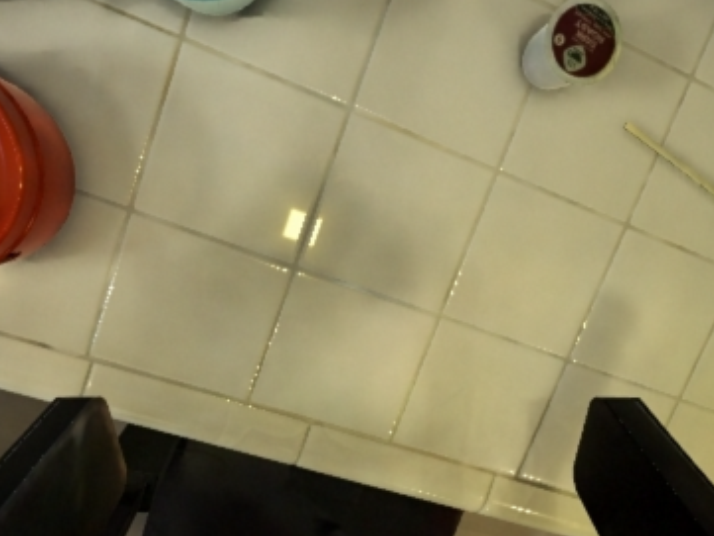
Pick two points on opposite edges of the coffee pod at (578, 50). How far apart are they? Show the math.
Real size ≈ 4.9 cm
Edge pixels: (546, 24), (606, 74)
Size in the image = √((606 − 546)² + (74 − 24)²) = 78 px
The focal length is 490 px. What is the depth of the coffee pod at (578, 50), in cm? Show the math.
Distance from the camera = focal length × real size ÷ size in the image = 490 × 4.9 ÷ 78 = 30.8 cm
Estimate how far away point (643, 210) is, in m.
0.37
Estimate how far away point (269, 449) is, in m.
0.36
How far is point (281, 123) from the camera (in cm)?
31.9
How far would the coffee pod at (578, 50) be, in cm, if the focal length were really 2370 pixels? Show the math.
Distance from the camera = focal length × real size ÷ size in the image = 2370 × 4.9 ÷ 78 = 148.9 cm
